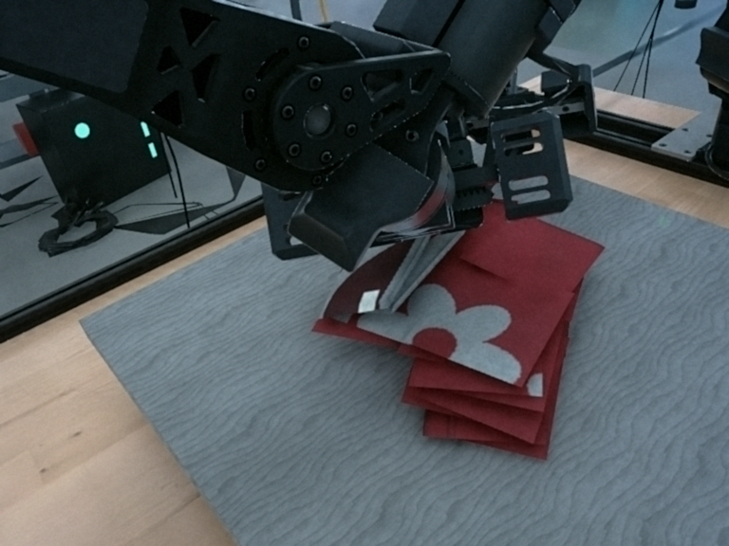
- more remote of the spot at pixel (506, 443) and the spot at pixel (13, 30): the spot at pixel (506, 443)
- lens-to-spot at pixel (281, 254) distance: 38cm
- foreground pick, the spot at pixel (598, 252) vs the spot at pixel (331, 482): the spot at pixel (331, 482)
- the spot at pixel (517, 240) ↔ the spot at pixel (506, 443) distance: 16cm
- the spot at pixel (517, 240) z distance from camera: 44cm
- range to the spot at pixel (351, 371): 41cm
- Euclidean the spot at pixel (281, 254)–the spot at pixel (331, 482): 14cm
